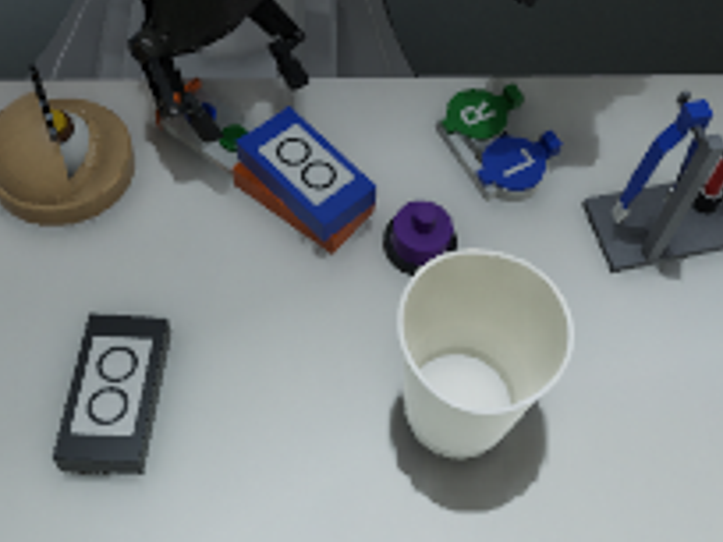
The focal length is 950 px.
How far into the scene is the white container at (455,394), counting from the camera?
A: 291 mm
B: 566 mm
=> B
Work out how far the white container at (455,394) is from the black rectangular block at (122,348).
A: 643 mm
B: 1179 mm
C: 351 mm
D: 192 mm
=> D
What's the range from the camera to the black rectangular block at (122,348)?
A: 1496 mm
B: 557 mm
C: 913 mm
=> B
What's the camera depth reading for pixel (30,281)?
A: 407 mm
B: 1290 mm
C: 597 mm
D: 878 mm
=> C
